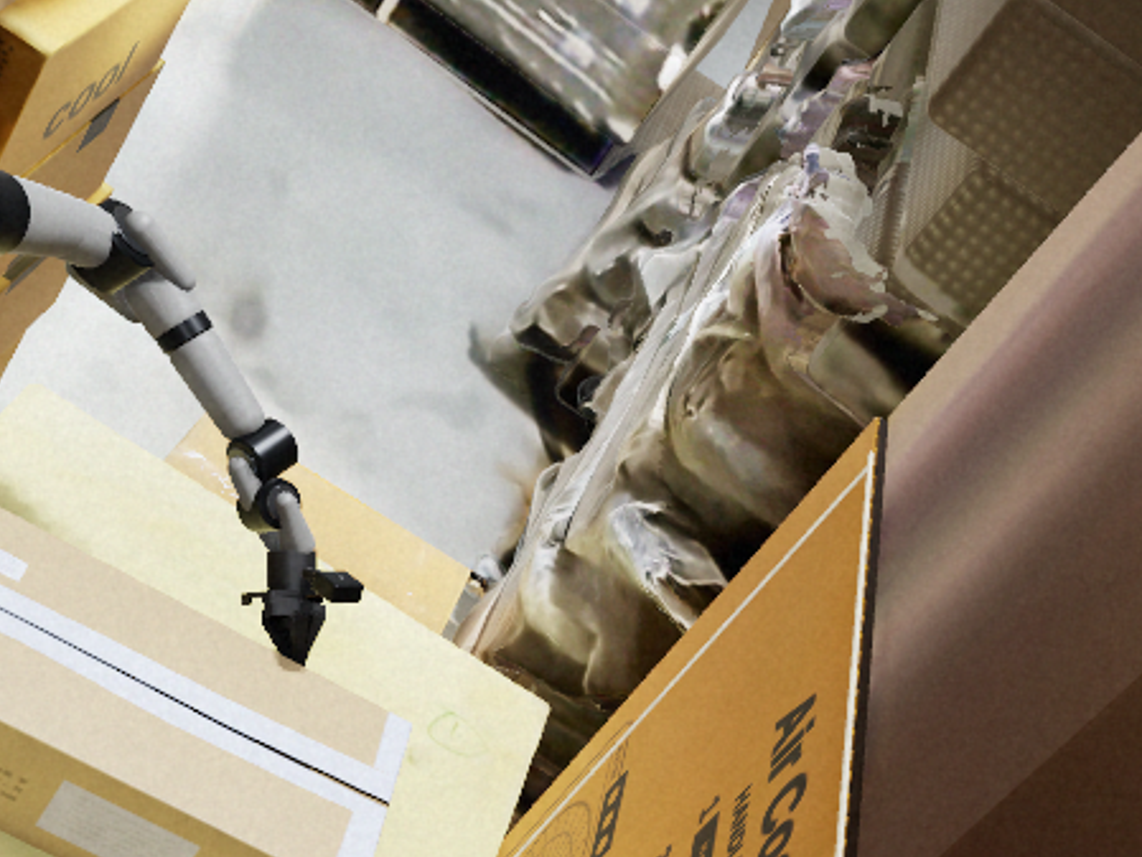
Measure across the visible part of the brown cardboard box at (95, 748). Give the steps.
Actual span ≈ 29.7 cm
Endpoints: (42, 851), (175, 598)
Span in pixels = sqrt((175 - 42)^2 + (851 - 598)^2) = 286 px
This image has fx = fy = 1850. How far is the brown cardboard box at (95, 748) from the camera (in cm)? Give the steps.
Depth = focal length * actual span / span in pixels = 1850 * 29.7 / 286 = 192.1 cm
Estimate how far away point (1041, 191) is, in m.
2.13
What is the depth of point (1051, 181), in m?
2.12
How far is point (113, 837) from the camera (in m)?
1.87
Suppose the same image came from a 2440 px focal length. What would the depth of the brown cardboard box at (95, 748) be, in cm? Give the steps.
Depth = focal length * actual span / span in pixels = 2440 * 29.7 / 286 = 253.4 cm
